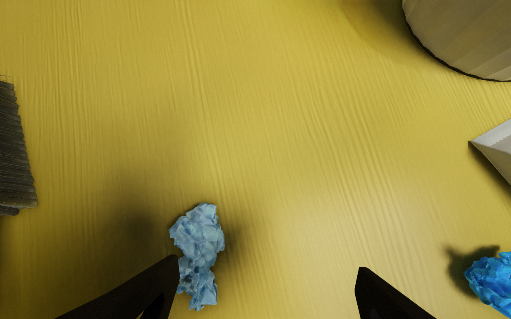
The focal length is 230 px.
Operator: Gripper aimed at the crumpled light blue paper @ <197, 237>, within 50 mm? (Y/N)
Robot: N.
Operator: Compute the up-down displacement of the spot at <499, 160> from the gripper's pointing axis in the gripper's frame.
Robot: 13 mm up.
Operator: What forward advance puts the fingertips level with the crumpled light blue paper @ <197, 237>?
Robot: Approximately 72 mm.
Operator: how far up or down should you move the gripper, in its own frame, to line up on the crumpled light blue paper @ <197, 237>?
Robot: 41 mm down.
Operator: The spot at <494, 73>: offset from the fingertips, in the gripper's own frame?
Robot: 206 mm to the right, 84 mm up and 166 mm forward.
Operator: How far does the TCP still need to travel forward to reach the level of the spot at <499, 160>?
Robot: Approximately 124 mm.
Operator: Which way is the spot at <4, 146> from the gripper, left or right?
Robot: Left.
